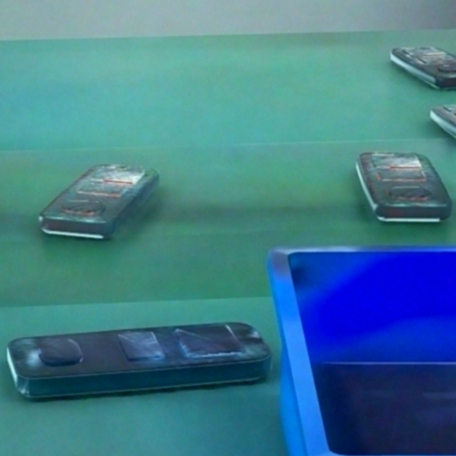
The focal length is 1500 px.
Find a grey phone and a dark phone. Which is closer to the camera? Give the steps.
Grey phone: pixel (69, 215), depth ≈ 87.5 cm
Dark phone: pixel (81, 364), depth ≈ 65.4 cm
Depths: 65.4 < 87.5
Closer: dark phone
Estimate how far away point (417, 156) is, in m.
0.983
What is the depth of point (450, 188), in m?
0.959
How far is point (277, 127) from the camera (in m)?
1.139
